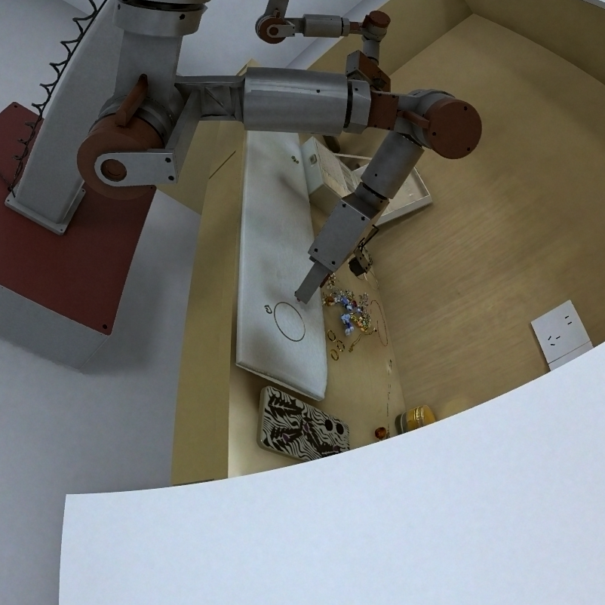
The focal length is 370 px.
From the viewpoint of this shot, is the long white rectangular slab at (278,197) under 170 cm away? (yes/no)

yes

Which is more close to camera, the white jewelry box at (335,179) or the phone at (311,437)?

the phone

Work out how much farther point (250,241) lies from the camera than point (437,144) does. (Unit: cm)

20.5 cm

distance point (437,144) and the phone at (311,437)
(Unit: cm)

37.1 cm

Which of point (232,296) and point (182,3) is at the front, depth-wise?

point (182,3)

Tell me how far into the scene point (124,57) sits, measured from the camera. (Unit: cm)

23.6 cm

